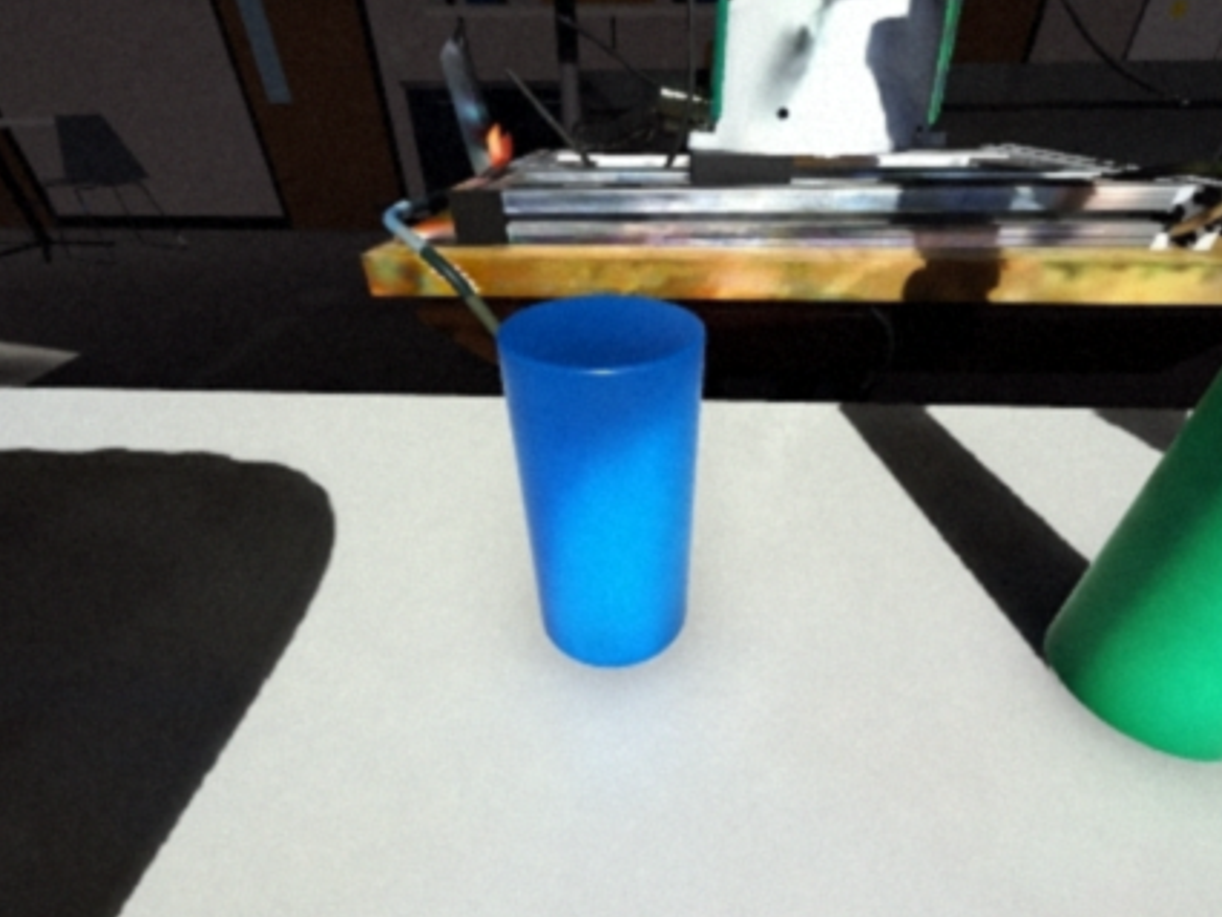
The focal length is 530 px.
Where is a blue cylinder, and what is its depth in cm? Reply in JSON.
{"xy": [582, 389], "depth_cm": 6.6}
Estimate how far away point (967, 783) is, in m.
0.08
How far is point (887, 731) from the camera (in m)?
0.09
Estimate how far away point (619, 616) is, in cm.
8.9
